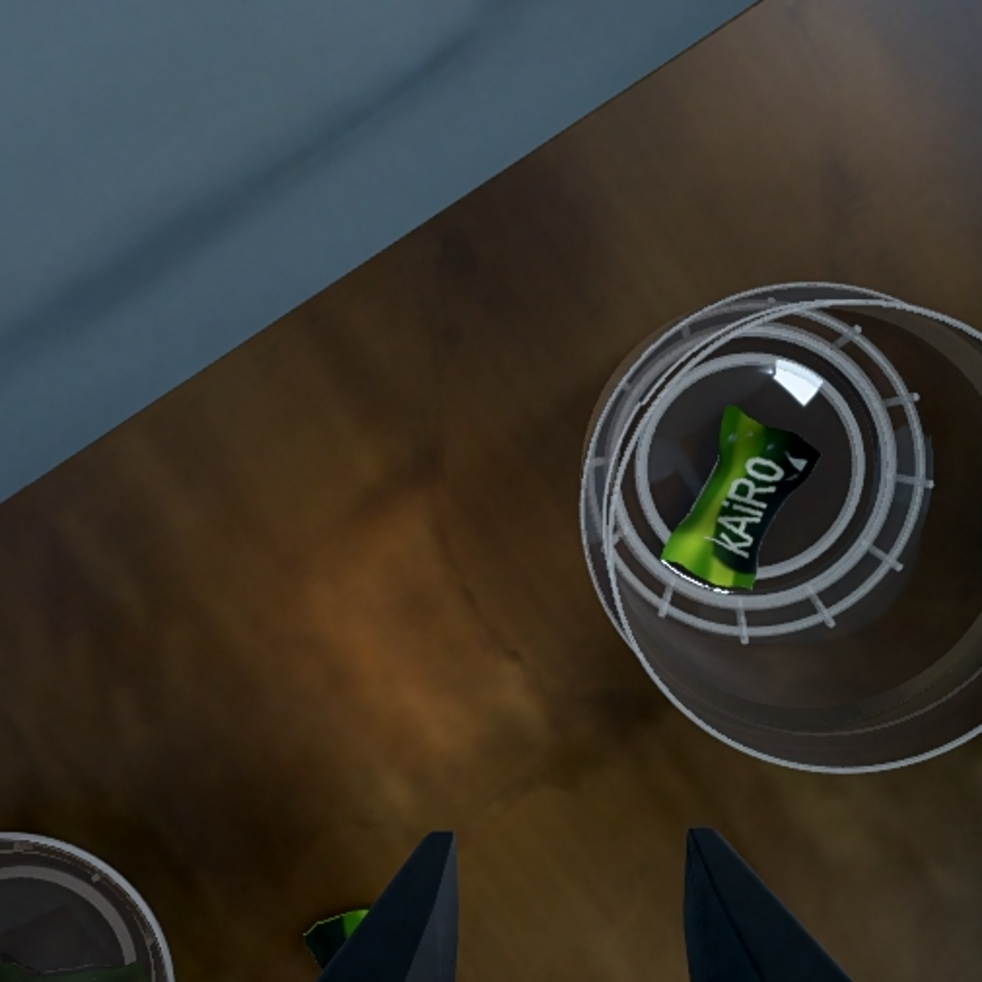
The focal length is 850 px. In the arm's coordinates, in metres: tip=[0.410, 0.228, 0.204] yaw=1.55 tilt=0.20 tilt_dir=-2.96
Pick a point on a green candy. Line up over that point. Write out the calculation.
Green candy: pixel (716, 555)
Going straight down, the gripper lands at: (578, 568)
Gap right in the picture ≈ 0.036 m
Gap up in the picture ≈ 0.007 m
Picture right, in the arm's axes = (cos(yaw), sin(yaw)) = (cos(1.55), sin(1.55)) = (0.021, 1.000)
Picture up, in the arm's axes = (-sin(yaw), cos(yaw)) = (-1.000, 0.021)
Move = gap right · picture right + gap up · picture up = 0.036 · (0.021, 1.000) + 0.007 · (-1.000, 0.021) = (-0.006, 0.036) m
New position = tip + move = (0.410, 0.228) + (-0.006, 0.036) = (0.404, 0.264) m
Length of the move = √((-0.006)² + 0.036²) = 0.036 m
Already lined up (within 0.02 m)? 0.036 ≥ 0.02, so no
